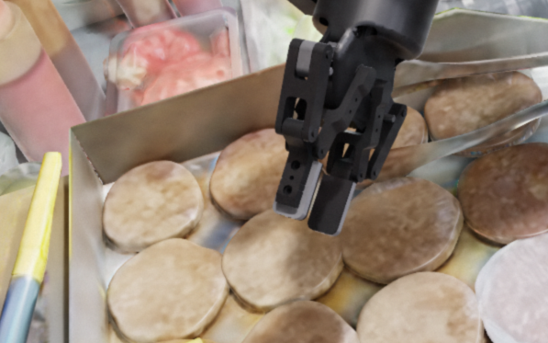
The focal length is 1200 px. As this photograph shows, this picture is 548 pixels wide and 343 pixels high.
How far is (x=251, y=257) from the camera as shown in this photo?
981mm

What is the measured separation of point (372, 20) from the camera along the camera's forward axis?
0.736 metres

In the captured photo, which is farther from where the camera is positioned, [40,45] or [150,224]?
[40,45]

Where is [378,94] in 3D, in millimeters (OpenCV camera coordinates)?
(67, -50, 768)

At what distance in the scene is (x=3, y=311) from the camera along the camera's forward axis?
3.185ft

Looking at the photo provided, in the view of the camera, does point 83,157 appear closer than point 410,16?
No

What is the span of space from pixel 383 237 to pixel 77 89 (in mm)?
508

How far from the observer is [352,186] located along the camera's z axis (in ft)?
2.554

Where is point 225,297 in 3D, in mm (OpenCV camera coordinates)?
(-40, 102, 972)

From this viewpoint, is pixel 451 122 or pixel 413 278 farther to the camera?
pixel 451 122

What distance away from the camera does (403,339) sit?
2.923ft

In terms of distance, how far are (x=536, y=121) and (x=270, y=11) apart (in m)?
0.510

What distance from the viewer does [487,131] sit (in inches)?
38.83

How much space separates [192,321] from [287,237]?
10.5 cm

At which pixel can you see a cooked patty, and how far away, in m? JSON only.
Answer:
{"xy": [381, 233], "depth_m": 0.961}

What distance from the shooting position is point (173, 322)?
0.960 meters

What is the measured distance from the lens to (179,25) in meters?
1.370

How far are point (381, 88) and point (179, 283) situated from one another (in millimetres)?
299
